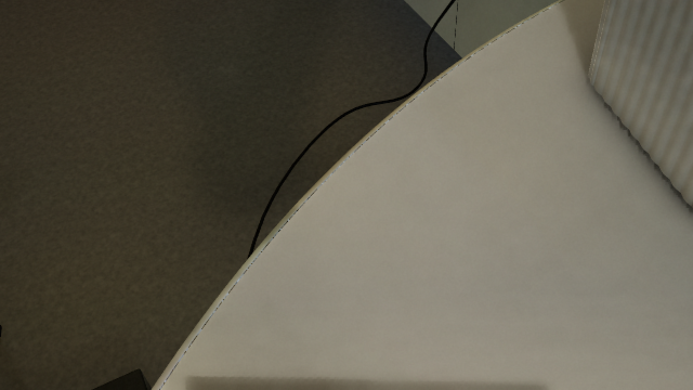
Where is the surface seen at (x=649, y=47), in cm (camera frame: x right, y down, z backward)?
(10.0, -4.9, -23.0)

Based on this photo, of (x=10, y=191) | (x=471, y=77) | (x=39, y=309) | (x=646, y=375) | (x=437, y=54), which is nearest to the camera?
(x=646, y=375)

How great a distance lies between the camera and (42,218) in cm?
169.2

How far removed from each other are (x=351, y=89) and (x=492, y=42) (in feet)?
5.451

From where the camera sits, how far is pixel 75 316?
1504mm

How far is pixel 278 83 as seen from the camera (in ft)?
6.479

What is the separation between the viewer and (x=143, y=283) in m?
1.552

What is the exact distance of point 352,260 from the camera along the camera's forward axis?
0.228m

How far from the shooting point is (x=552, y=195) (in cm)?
24.2

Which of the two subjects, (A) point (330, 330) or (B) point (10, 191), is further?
(B) point (10, 191)

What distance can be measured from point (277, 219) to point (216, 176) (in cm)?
22.2

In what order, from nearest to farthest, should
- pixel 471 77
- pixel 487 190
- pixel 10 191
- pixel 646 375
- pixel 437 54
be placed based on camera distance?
pixel 646 375 < pixel 487 190 < pixel 471 77 < pixel 10 191 < pixel 437 54

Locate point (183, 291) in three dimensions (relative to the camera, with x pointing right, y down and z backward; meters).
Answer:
(-0.359, 0.214, -1.532)

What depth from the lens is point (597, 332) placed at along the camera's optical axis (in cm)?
20.7

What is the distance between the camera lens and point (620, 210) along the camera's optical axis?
9.28 inches

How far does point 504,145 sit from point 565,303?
69 mm

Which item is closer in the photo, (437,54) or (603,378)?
(603,378)

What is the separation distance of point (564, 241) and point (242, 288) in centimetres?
10.7

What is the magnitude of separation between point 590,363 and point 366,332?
66 millimetres

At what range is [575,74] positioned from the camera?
0.928 feet

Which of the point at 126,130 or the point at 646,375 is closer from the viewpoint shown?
the point at 646,375

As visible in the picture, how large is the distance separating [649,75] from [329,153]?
5.116ft

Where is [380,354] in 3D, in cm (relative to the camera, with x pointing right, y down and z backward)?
(1.0, 4.7, -20.6)
